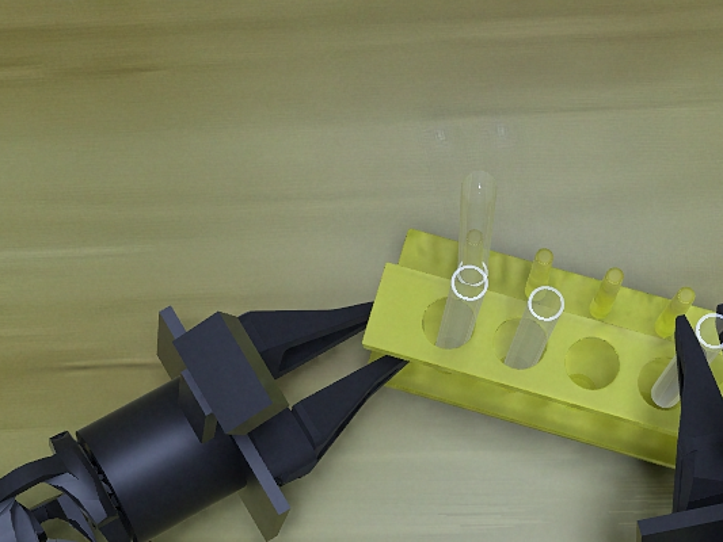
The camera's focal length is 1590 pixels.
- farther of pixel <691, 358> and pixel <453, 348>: pixel <453, 348>
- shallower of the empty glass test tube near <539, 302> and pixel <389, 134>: the empty glass test tube near <539, 302>
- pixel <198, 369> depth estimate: 0.612 m
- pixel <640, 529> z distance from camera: 0.521 m
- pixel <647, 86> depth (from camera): 0.806 m
